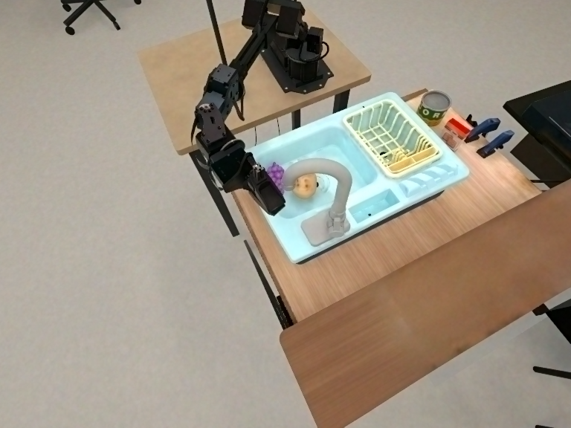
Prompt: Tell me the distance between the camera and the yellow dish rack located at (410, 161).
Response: 57.1 cm.

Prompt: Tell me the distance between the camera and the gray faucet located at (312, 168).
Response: 35.3 cm.

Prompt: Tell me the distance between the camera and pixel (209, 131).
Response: 38.2 cm.

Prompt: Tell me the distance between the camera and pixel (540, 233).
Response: 47.6 cm.

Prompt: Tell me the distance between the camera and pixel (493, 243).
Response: 47.2 cm.

